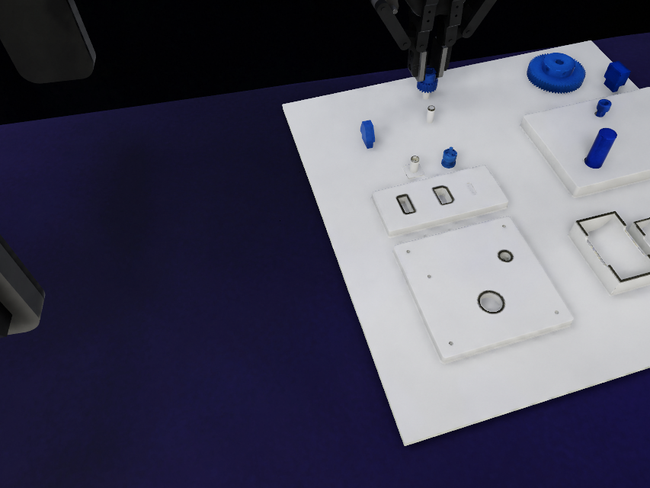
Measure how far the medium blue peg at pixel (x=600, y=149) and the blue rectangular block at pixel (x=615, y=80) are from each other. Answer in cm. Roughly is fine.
14

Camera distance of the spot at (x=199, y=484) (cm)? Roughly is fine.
37

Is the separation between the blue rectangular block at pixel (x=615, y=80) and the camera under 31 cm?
No

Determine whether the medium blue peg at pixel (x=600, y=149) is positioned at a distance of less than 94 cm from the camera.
Yes

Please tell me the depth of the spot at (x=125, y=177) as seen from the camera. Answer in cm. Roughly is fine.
55

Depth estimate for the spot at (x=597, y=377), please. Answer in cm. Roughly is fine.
40

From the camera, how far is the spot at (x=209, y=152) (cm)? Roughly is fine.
57

